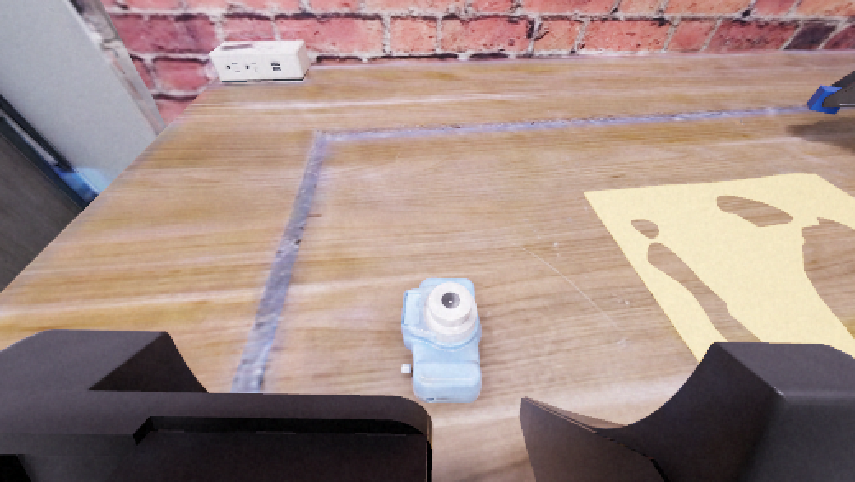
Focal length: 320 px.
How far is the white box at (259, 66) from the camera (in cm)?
57.8
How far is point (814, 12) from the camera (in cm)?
68.2
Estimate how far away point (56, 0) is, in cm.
103.3
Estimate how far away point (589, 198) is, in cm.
35.1
